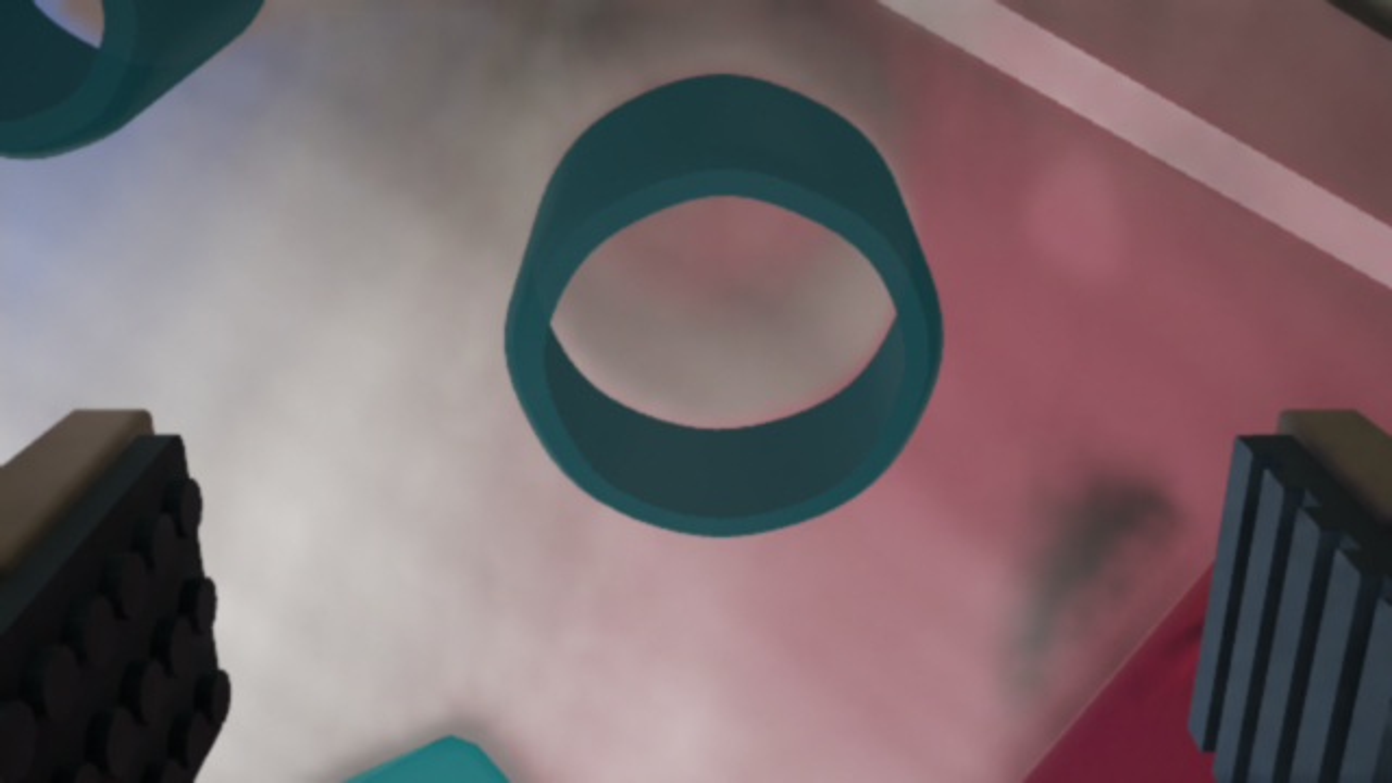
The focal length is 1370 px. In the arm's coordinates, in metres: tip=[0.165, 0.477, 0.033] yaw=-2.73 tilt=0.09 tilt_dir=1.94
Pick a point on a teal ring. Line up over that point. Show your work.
Teal ring: at (616, 457)
Going straight down, the gripper lands at: (709, 230)
Error right in the picture ≈ -0.008 m
Error up in the picture ≈ -0.018 m
Picture right, in the arm's axes = (cos(yaw), sin(yaw)) = (cos(-2.73), sin(-2.73)) = (-0.916, -0.400)
Picture up, in the arm's axes = (-sin(yaw), cos(yaw)) = (0.400, -0.916)
Move = error right × picture right + error up × picture up = -0.008 × (-0.916, -0.400) + (-0.018) × (0.400, -0.916) = (0.000, 0.020) m
Goal = tip + move = (0.165, 0.477) + (0.000, 0.020) = (0.165, 0.497) m
Distance to move = √(0.000² + 0.020²) = 0.02000 m
Lined up before the move (within 0.02 m)? 0.02000 ≥ 0.02, so no
